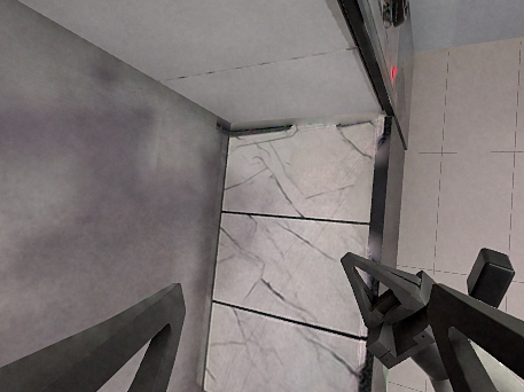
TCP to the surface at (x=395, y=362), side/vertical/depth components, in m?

right: 0.101 meters; down: 0.182 meters; forward: 0.127 meters

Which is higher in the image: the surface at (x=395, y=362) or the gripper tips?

the gripper tips

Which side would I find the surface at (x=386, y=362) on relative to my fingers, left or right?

right

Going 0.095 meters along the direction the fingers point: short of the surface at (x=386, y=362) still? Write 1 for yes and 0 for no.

1

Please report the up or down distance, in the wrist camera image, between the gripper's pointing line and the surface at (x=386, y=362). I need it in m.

down: 0.185 meters

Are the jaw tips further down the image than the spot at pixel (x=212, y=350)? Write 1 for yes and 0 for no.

0

